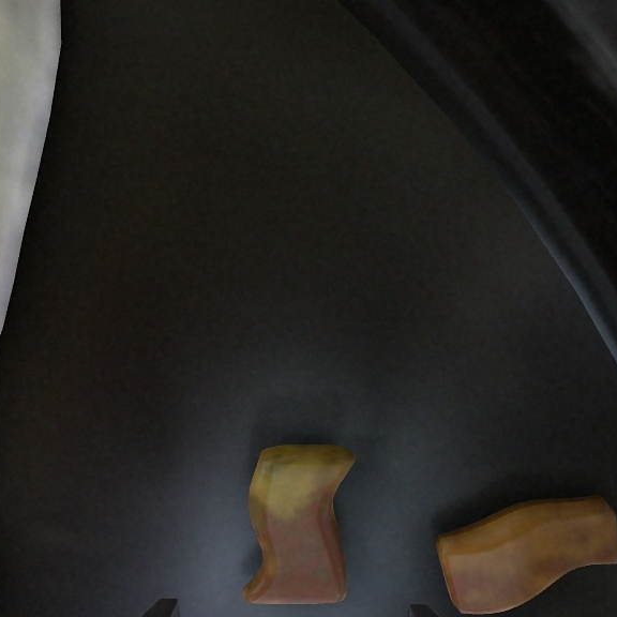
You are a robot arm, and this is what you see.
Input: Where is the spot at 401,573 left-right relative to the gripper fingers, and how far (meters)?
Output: 0.020 m right
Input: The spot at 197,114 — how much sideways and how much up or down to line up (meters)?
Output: 0.015 m left, 0.074 m up
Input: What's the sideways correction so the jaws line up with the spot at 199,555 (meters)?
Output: 0.017 m left
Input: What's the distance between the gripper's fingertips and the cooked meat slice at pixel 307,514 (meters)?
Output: 0.020 m
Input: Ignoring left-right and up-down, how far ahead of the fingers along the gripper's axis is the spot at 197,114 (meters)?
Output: 0.024 m
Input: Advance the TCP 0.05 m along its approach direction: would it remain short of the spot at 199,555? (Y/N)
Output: N
